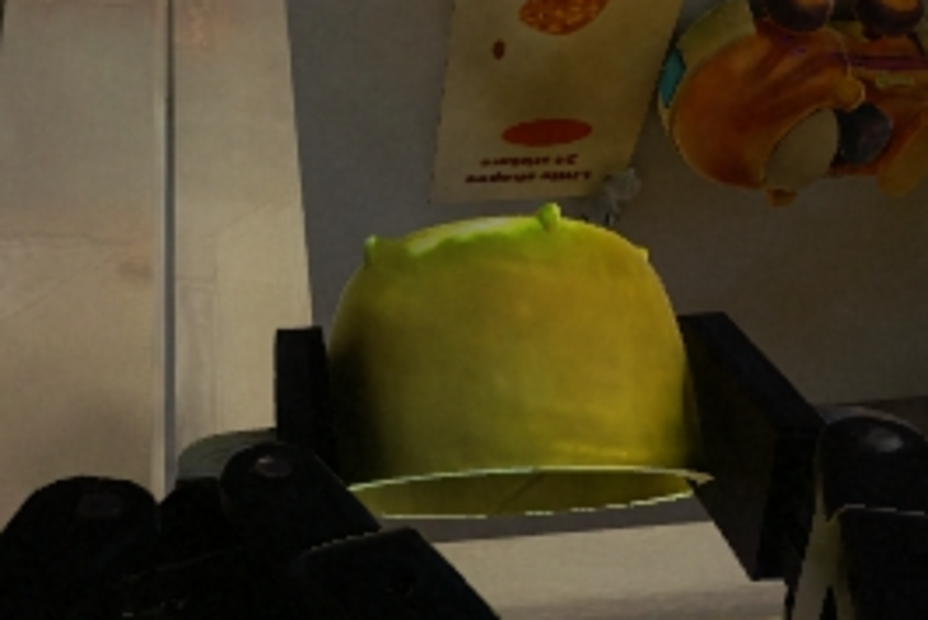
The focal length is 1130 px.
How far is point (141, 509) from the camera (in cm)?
11.5
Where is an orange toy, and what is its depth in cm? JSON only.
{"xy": [768, 103], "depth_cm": 49.2}
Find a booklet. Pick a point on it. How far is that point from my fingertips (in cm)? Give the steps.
Where the fingertips would meet: pixel (493, 370), depth ≈ 17.1 cm
Booklet: pixel (579, 50), depth ≈ 52.8 cm
Ahead = object depth − fingertip depth = 52.8 − 17.1 = 35.7 cm
Right of the fingertips ≈ 9.5 cm
Down from the fingertips ≈ -16.4 cm
Distance = √(ahead² + right² + down²) = √(35.7² + 9.5² + (-16.4)²) = 40.4 cm
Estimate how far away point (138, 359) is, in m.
0.329
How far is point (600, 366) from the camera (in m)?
0.143
